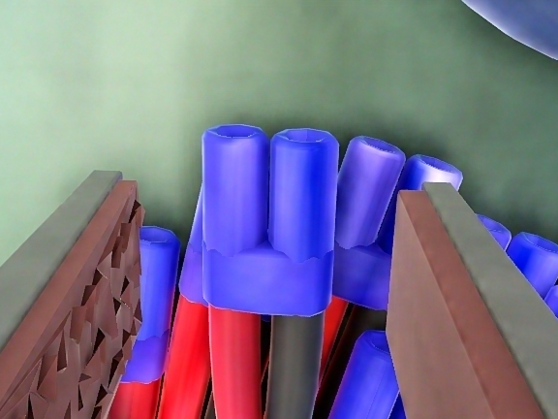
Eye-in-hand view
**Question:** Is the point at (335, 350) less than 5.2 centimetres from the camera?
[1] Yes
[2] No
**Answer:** 2

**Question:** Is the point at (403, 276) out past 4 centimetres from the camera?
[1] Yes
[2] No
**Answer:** 1

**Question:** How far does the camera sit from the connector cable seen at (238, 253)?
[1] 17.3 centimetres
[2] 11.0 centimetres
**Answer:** 2

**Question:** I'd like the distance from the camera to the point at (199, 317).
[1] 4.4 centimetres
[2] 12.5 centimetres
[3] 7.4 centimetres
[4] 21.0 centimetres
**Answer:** 2

